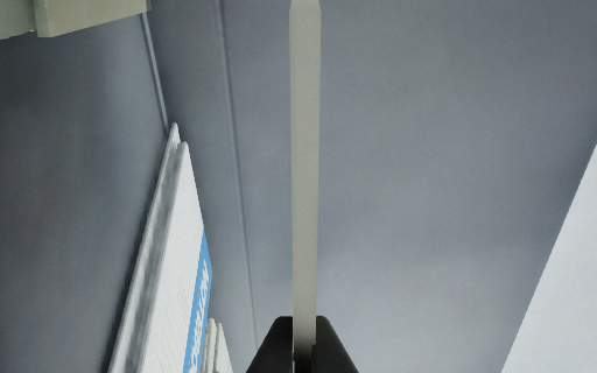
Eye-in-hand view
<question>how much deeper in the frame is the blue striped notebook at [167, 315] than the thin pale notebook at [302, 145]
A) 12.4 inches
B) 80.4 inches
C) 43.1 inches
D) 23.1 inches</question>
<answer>A)</answer>
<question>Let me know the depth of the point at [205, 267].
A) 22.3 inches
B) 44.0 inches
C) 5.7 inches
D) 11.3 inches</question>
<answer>A)</answer>
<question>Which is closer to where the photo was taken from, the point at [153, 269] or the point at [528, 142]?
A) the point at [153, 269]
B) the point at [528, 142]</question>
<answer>A)</answer>
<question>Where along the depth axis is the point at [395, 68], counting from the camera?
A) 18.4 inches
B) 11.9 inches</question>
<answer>A)</answer>
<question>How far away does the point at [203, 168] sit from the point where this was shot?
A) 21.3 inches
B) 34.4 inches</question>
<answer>A)</answer>
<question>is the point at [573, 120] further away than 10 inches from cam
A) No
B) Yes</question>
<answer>B)</answer>
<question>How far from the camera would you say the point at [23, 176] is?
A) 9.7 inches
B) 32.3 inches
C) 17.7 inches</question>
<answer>A)</answer>
